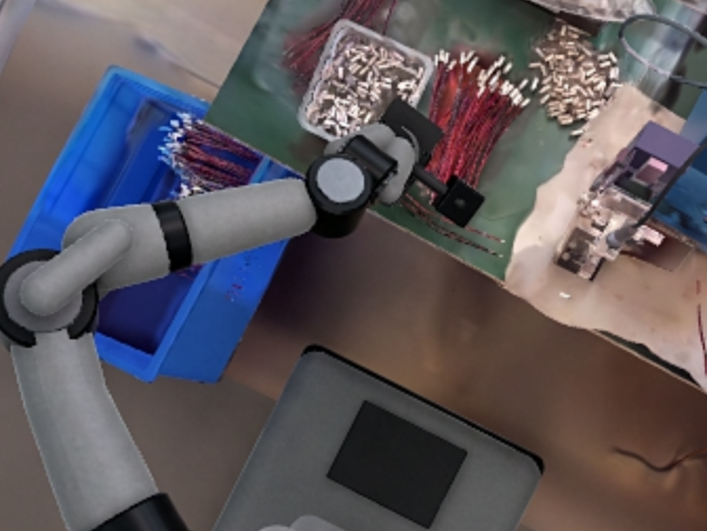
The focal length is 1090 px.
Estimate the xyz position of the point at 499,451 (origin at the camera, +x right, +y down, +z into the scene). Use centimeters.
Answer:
(25.1, 31.9, 185.3)

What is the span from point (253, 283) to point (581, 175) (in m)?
0.692

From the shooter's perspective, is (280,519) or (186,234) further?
(280,519)

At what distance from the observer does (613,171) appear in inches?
42.58

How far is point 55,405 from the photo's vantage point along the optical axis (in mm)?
901

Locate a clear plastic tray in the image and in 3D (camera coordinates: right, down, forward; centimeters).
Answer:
[337, 112], at (-1.8, -18.3, 135.1)

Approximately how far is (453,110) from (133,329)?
0.717 m

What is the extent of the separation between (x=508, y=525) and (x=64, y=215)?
2.994 ft

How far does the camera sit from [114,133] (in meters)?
1.894

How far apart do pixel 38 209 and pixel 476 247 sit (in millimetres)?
811

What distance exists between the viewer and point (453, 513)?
6.040 feet

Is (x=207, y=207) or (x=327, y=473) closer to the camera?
(x=207, y=207)

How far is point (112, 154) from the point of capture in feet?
6.284

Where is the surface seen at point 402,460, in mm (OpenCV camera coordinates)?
(84, 332, 1849)

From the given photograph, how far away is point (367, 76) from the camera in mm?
1356

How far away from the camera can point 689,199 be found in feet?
3.859

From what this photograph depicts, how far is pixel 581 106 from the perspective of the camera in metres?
1.342

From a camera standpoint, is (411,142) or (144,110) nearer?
(411,142)
